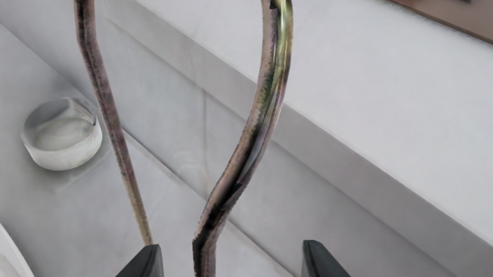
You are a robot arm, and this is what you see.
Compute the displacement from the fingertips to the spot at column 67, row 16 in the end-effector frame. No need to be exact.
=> left: 0.12 m, up: 0.00 m, forward: 0.24 m
